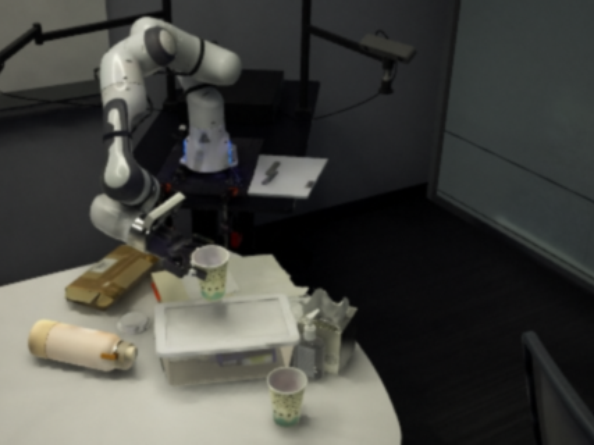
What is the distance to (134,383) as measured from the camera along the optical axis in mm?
1845

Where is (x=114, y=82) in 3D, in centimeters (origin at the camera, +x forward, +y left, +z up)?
(190.3, 44.7, 34.3)

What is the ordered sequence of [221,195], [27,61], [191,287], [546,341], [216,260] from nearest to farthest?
1. [216,260]
2. [191,287]
3. [221,195]
4. [27,61]
5. [546,341]

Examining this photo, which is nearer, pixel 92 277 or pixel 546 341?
pixel 92 277

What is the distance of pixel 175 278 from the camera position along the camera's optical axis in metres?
2.170

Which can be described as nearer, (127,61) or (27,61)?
(127,61)

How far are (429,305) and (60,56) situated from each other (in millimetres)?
1845

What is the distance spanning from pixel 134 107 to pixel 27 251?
1.608 metres

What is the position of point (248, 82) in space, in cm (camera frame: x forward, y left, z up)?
(308.7, 19.3, 55.4)

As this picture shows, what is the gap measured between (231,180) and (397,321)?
3.943ft

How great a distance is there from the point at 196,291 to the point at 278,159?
2.258 feet

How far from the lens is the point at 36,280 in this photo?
7.283 feet

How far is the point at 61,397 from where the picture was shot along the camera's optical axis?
5.890 ft

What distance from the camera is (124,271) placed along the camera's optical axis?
2.152 m

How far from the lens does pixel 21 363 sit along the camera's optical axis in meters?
1.895

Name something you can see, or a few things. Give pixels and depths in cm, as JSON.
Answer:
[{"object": "clear plastic container", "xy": [198, 365], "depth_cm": 181.1}, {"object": "brown cardboard box", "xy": [113, 271], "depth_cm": 215.9}, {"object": "paper cup", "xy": [207, 262], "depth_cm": 186.2}, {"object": "pump bottle", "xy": [303, 359], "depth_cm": 184.9}]

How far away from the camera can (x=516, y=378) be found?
3010 millimetres

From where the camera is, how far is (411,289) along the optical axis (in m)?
3.529
